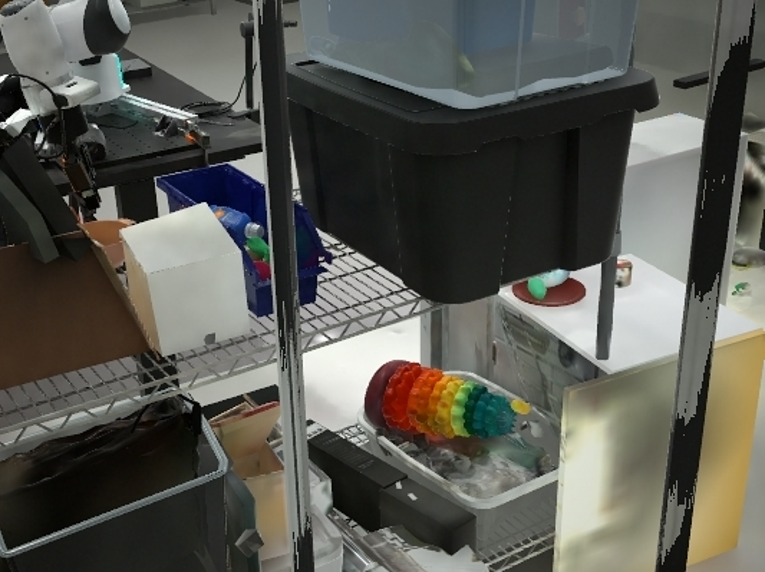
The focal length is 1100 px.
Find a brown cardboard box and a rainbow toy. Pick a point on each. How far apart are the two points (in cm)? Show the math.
Brown cardboard box: at (26, 301), depth ≈ 146.2 cm
Rainbow toy: at (412, 402), depth ≈ 214.2 cm
Gap across the image ≈ 61.3 cm
Depth gap = 214.2 − 146.2 = 68.0 cm
Straight-line distance = √(gap across the image² + depth gap²) = √(61.3² + 68.0²) = 91.6 cm
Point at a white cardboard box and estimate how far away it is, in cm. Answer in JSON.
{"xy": [184, 286], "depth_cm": 153.9}
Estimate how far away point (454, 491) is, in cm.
200.1
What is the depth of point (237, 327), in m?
1.608
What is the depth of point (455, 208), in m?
1.572
